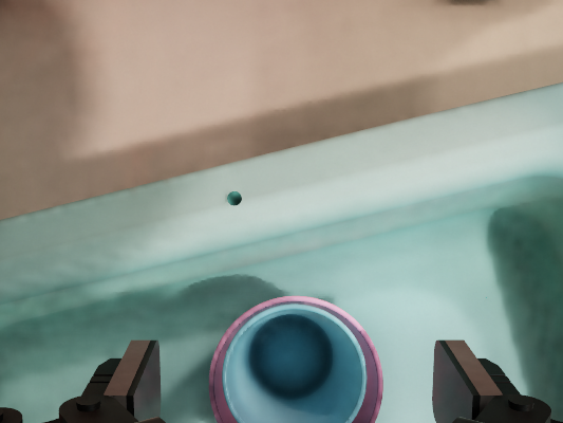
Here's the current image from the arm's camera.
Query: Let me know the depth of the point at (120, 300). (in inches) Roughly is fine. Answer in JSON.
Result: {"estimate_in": 10}
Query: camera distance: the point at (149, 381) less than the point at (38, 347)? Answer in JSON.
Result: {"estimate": true}
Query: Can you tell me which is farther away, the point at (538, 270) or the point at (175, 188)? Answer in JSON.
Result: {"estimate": "point at (538, 270)"}
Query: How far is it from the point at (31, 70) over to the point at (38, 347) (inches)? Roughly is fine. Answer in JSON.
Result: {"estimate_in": 5}
